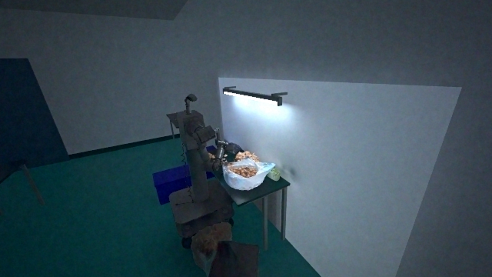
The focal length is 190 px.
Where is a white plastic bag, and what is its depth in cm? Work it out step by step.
Pixel: (244, 183)
Edge pixels: (225, 180), (275, 165)
Size in pixels = sqrt((275 - 225)**2 + (180 - 165)**2) = 52 px
Actual size ~ 45.6 cm
Distance = focal length * actual size / size in pixels = 190 * 45.6 / 52 = 166.6 cm
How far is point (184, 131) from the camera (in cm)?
158.2
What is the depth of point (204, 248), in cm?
162.9
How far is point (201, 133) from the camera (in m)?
1.371
